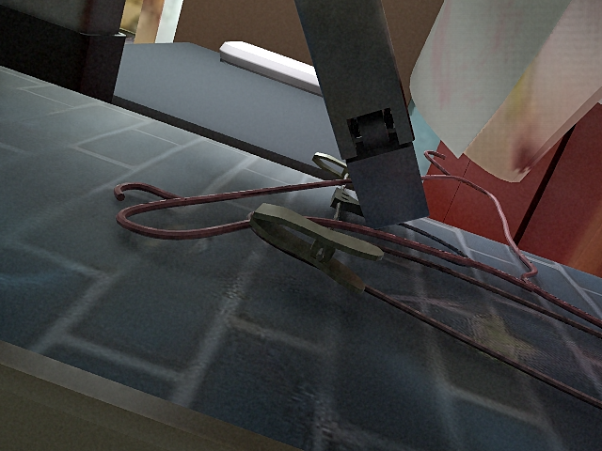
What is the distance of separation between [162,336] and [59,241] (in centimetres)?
6.0

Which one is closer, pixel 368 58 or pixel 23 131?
pixel 368 58

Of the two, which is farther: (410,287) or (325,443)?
(410,287)

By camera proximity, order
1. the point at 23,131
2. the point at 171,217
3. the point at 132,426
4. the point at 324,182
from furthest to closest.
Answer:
the point at 324,182, the point at 23,131, the point at 171,217, the point at 132,426

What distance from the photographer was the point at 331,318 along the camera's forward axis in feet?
0.707

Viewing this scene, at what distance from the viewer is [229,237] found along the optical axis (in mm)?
256

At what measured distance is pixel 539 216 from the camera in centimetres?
97.2

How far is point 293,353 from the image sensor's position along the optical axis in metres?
0.184

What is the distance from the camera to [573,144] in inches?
36.88

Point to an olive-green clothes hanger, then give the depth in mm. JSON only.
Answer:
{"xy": [360, 249], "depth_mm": 215}

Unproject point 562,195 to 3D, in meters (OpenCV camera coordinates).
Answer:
(0.402, -0.046, 0.910)

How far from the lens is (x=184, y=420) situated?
0.261 ft

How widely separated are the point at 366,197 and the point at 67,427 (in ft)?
0.762

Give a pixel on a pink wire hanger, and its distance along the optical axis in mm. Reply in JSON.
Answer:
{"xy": [213, 231], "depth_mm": 220}

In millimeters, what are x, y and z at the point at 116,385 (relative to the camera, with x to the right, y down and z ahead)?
(-26, 22, 82)

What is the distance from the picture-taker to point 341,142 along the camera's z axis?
277 mm

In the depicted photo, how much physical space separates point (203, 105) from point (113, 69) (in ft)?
3.479

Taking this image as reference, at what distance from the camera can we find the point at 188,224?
0.835 feet

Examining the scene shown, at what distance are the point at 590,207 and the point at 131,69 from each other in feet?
5.610
